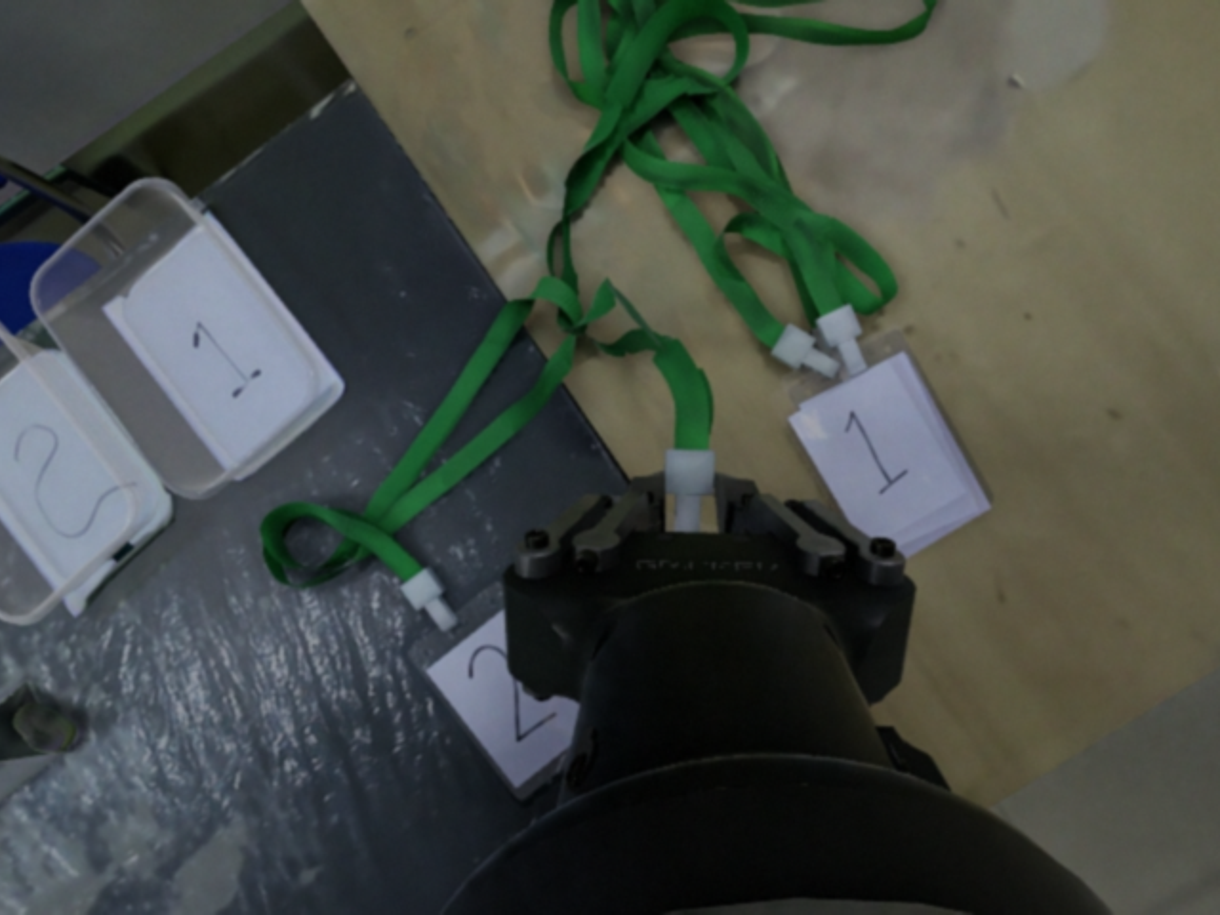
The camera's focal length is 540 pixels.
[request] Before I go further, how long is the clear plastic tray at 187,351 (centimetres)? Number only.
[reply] 17.3
